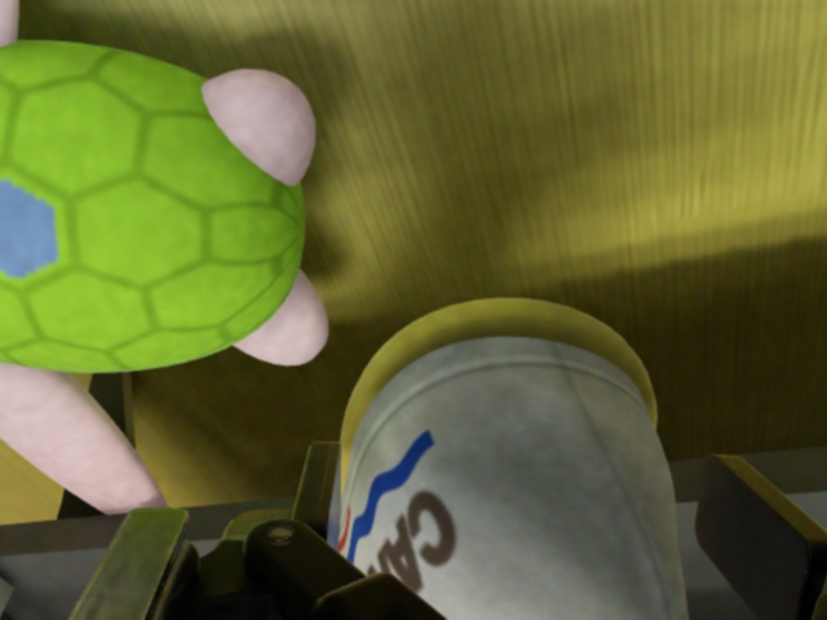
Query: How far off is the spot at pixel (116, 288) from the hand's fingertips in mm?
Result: I estimate 118 millimetres.
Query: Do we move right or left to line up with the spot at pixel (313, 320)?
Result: Easy: left.
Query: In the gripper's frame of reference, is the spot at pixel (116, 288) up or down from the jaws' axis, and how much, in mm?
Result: Move 36 millimetres up.
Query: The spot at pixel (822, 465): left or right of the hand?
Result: Confirmed: right.
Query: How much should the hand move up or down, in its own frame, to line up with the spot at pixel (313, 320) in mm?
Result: That's 13 millimetres up, gripper frame.
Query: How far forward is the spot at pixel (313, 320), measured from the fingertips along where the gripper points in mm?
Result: 89 millimetres.
